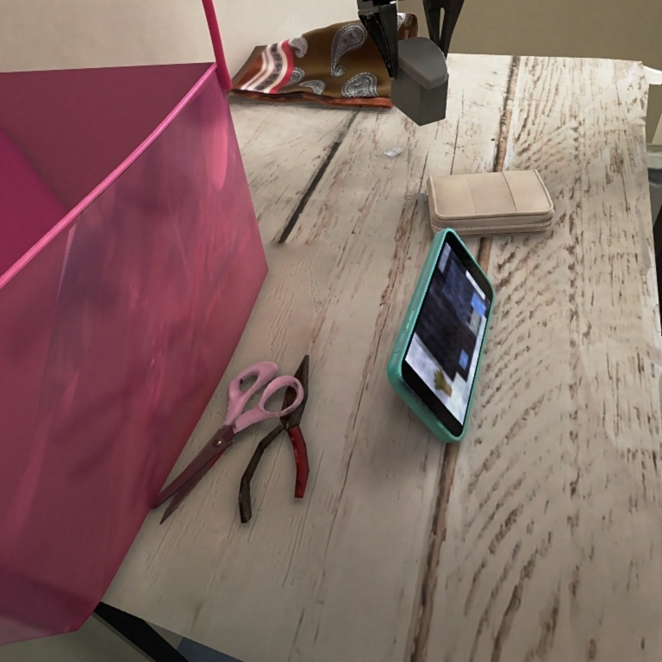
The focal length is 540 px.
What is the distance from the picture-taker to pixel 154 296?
0.332m

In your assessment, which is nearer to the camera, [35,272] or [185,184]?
[35,272]

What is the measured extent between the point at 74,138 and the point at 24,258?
0.282 metres

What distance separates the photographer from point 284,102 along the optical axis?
2.602 ft

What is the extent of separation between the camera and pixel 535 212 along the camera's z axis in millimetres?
503

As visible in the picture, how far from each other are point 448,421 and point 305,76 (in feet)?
2.131

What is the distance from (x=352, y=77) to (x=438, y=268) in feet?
1.674

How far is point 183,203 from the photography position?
351 mm

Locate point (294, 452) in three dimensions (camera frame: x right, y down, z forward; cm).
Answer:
(-2.5, 8.3, 37.4)

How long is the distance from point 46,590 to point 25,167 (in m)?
0.388

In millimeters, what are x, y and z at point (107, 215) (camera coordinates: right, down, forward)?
(-117, -60, 283)

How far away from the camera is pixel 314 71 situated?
0.815 meters

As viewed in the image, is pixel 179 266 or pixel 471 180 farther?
pixel 471 180

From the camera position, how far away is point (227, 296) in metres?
0.429

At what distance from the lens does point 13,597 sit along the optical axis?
0.845 ft

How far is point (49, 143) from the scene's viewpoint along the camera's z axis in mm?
479

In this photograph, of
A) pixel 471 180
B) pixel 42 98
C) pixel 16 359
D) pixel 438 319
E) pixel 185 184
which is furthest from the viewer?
pixel 471 180
